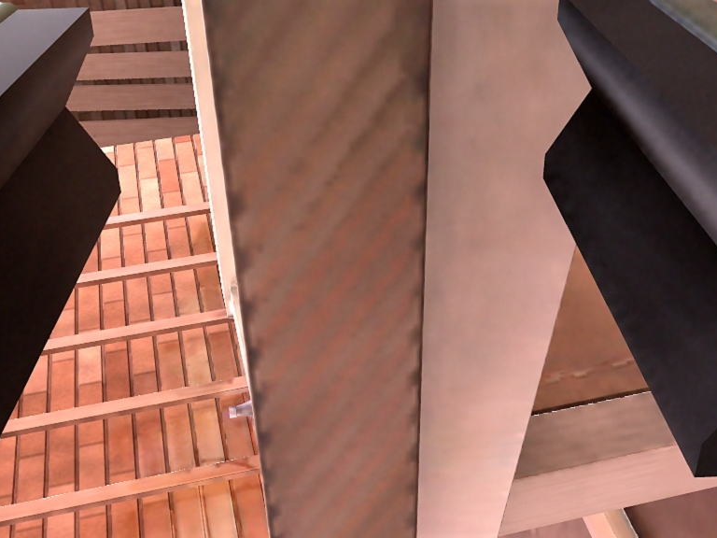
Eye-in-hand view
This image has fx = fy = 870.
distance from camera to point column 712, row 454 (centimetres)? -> 5.8
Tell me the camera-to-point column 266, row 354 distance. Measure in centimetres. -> 8.7
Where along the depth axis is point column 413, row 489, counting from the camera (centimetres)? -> 10.4
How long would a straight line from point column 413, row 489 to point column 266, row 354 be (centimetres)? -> 2.9
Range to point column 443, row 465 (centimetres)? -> 22.0
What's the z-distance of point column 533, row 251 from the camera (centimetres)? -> 17.0
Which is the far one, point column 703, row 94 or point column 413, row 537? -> point column 413, row 537
